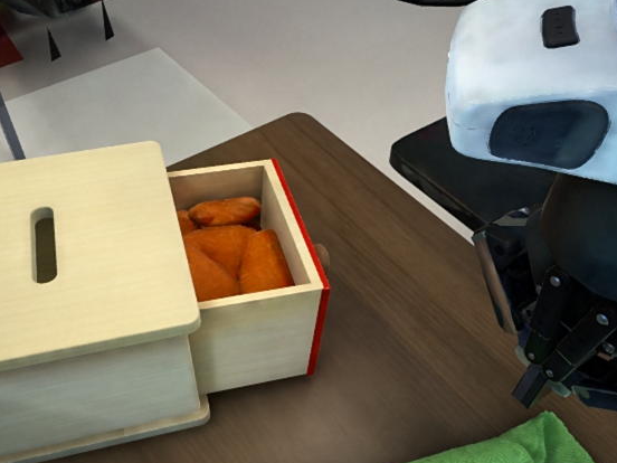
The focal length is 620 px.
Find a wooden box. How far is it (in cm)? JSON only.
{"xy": [35, 357], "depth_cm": 29.5}
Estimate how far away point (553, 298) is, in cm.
28.0
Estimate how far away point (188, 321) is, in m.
0.305
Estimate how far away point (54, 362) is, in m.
0.312
